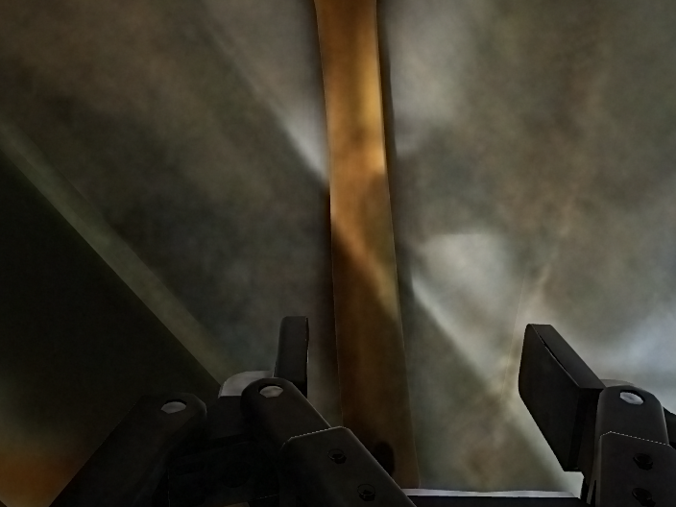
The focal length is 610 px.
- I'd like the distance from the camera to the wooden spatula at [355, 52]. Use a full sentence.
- The camera depth at the wooden spatula at [355, 52] is 226mm.
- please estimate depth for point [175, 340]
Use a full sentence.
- From the lens, point [175, 340] is about 239mm away.
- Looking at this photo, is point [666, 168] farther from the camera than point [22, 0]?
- Yes
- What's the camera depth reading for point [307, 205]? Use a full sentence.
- The camera sees point [307, 205] at a depth of 246mm.
